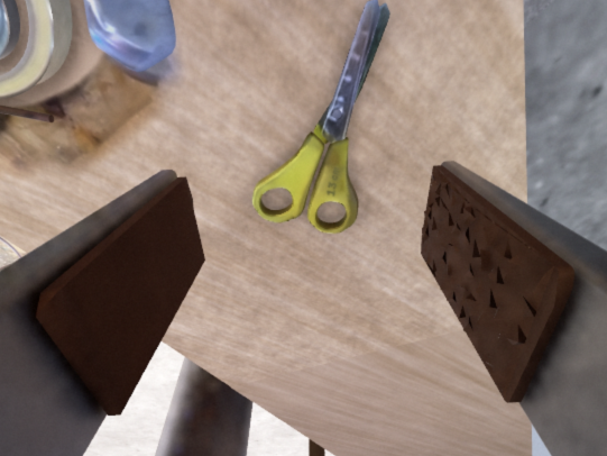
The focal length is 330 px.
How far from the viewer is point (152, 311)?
62 millimetres

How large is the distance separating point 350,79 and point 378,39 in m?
0.020

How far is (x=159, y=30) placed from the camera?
154 millimetres

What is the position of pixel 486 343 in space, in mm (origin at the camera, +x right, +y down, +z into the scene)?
(32, 20, 54)

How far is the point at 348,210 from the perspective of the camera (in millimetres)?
210

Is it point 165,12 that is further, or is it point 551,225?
point 165,12

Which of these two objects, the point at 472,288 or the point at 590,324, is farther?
the point at 472,288

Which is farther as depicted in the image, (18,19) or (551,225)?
(18,19)

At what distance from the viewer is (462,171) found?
71 mm

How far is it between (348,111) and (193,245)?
0.395 feet

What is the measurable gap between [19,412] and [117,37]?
16.5cm

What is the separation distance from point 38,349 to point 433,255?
0.249 feet

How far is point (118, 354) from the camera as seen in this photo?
0.052m

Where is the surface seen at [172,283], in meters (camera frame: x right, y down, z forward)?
(-0.028, 0.012, 0.071)

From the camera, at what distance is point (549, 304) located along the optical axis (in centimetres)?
3.9

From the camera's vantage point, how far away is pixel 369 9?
0.143 meters

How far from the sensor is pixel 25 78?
15.6cm
